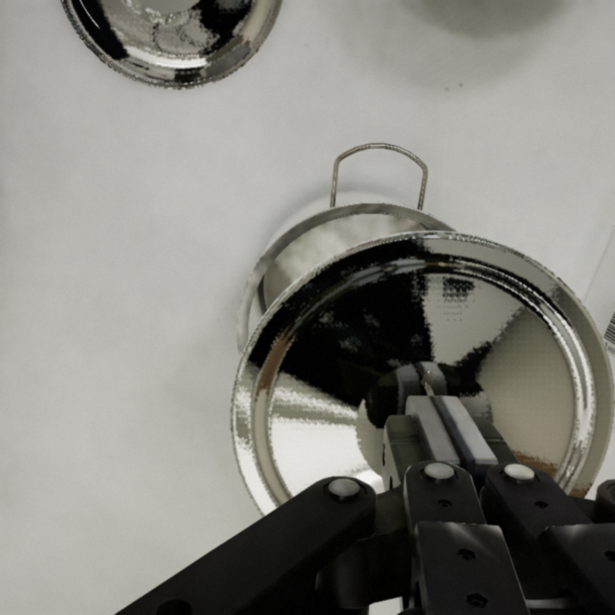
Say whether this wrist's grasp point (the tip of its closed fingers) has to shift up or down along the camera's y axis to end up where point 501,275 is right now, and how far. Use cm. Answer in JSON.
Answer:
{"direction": "up", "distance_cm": 3.9}

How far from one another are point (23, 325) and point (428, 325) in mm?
218

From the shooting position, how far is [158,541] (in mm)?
344

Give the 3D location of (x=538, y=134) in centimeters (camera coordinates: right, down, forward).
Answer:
(10.1, -7.6, 28.7)

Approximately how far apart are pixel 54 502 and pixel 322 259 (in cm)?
18.6

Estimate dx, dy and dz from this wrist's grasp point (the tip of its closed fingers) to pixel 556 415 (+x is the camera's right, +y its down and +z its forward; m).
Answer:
(0.035, -0.003, 0.006)

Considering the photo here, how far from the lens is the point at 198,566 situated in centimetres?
9.4

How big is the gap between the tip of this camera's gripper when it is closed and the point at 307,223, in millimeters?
93

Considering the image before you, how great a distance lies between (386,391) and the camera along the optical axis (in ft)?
0.549

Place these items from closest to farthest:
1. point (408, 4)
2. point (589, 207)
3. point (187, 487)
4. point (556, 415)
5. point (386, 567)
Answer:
point (386, 567)
point (556, 415)
point (408, 4)
point (589, 207)
point (187, 487)

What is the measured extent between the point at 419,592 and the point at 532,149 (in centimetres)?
23.8

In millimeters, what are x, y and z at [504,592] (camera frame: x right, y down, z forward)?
(25, 36, 83)

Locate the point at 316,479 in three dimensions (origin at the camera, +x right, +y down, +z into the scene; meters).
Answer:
(0.002, 0.046, 0.176)

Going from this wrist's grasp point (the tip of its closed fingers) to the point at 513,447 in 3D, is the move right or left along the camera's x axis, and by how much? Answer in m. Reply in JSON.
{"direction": "right", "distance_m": 0.024}

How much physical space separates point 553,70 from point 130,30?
17.7cm

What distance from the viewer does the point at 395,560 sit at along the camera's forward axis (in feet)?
0.371

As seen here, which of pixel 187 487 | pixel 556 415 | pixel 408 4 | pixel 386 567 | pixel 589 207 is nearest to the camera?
pixel 386 567

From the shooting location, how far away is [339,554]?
0.110m

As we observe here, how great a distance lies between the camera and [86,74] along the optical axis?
0.909ft

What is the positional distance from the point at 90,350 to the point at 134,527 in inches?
3.89

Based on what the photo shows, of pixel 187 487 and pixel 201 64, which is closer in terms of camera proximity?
pixel 201 64

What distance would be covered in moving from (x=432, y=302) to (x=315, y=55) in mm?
156

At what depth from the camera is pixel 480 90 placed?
282 mm

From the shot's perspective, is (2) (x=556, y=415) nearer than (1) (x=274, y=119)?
Yes

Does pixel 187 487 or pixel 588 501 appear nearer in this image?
pixel 588 501

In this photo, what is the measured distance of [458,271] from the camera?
0.162 m

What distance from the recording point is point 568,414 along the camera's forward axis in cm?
17.3
